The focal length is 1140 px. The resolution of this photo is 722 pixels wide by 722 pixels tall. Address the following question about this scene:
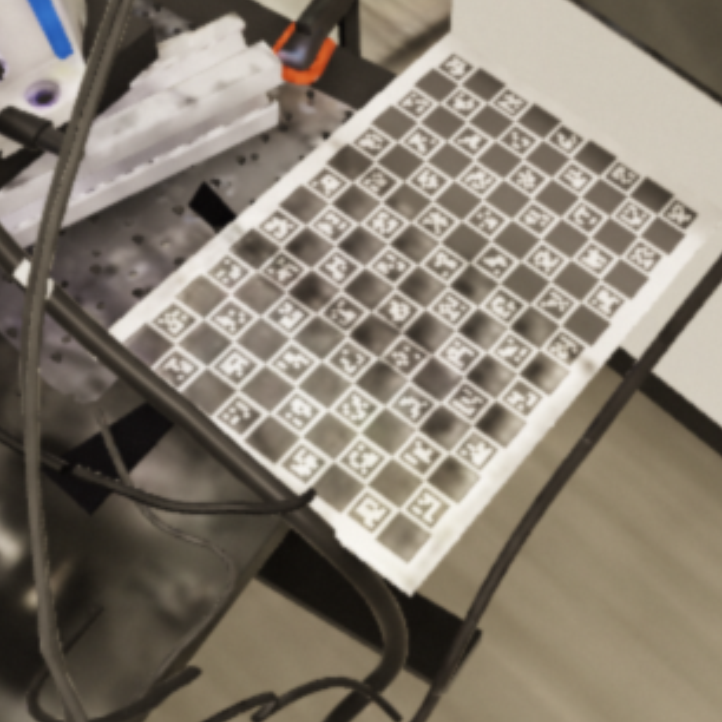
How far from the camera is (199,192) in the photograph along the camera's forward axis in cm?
65.1

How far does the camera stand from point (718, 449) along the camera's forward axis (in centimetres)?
148.8

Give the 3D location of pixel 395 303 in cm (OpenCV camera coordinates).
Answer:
(1.8, -2.9, 60.0)

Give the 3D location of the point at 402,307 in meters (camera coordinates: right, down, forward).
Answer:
(0.022, -0.027, 0.599)

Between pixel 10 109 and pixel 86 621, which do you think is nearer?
pixel 86 621

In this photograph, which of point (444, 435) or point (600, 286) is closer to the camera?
point (444, 435)

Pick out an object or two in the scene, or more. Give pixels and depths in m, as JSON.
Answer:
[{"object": "chequered calibration board", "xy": [458, 256], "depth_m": 0.620}]

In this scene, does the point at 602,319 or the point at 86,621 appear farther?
the point at 602,319

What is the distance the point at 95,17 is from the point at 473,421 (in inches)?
10.96

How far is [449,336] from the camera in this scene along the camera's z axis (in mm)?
592

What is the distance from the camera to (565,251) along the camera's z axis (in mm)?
627

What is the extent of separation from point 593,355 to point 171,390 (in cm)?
21.7

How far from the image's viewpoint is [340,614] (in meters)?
1.150

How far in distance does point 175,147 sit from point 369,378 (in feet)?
0.560

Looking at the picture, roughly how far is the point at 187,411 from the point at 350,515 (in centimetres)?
8.9

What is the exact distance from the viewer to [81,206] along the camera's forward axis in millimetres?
610

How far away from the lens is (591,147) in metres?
0.668

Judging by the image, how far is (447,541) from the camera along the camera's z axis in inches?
20.86
